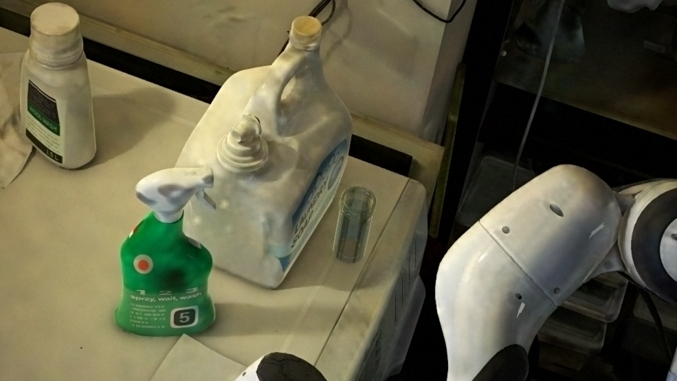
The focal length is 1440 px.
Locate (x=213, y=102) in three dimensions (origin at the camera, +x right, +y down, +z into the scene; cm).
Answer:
(-15.6, -11.0, 179.1)

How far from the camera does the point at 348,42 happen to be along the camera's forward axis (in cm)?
201.4

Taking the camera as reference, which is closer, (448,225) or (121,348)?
(121,348)

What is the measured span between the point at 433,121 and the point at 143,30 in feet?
1.500

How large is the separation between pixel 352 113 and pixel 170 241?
1.761 ft

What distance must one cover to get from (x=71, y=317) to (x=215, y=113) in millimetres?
304

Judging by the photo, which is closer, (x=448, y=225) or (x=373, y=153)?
(x=373, y=153)

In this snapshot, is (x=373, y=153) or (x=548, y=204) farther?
(x=373, y=153)

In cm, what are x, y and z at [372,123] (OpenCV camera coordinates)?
(5.0, -9.7, 209.4)

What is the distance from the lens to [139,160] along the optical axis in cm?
194.2

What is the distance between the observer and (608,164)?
2338mm

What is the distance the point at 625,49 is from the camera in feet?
7.627

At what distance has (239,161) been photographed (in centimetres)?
167.7

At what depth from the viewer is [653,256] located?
49.18 inches

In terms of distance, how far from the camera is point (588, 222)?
4.267ft

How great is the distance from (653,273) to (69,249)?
0.842 metres

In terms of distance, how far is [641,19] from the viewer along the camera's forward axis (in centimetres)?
237.9
